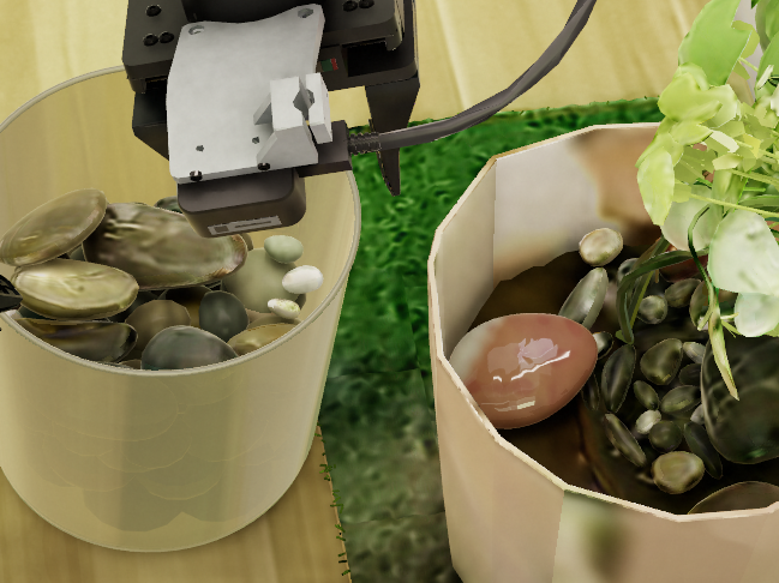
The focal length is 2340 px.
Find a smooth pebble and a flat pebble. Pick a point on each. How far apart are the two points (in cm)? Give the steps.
Smooth pebble: pixel (522, 367), depth ~ 99.5 cm
Flat pebble: pixel (58, 276), depth ~ 101.9 cm
Gap in the image plane ~ 20.5 cm
Depth gap = 101.9 - 99.5 = 2.4 cm
Total distance = sqrt(gap in the image plane**2 + depth gap**2) = sqrt(20.5**2 + 2.4**2) = 20.6 cm
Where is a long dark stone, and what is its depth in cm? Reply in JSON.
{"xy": [622, 359], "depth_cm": 101.2}
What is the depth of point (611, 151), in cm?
101.6
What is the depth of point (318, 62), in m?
0.852
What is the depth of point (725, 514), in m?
0.890
